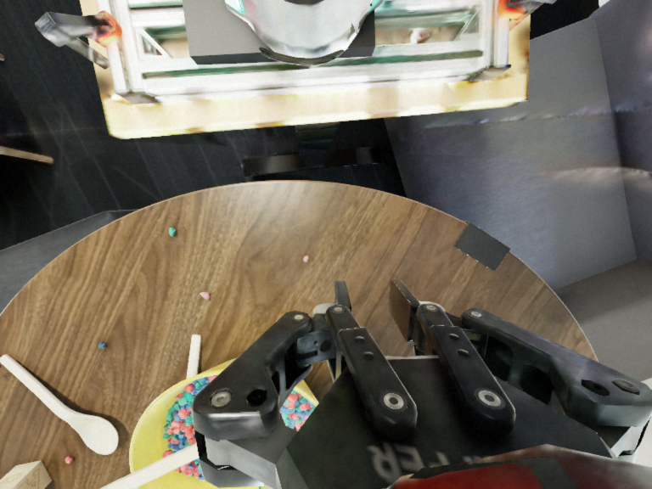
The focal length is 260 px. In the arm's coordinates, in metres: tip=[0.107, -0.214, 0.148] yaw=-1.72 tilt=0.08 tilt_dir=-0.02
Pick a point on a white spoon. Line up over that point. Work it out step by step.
White spoon: pixel (100, 441)
Going straight down, the gripper lands at: (349, 260)
Error right in the picture ≈ -0.263 m
Error up in the picture ≈ -0.196 m
Picture right, in the arm's axes = (cos(yaw), sin(yaw)) = (cos(-1.72), sin(-1.72)) = (-0.149, -0.989)
Picture up, in the arm's axes = (-sin(yaw), cos(yaw)) = (0.989, -0.149)
Move = error right × picture right + error up × picture up = -0.263 × (-0.149, -0.989) + (-0.196) × (0.989, -0.149) = (-0.155, 0.289) m
Goal = tip + move = (0.107, -0.214) + (-0.155, 0.289) = (-0.048, 0.075) m
Length of the move = √((-0.155)² + 0.289²) = 0.328 m
Already lined up (within 0.02 m)? 0.328 ≥ 0.02, so no
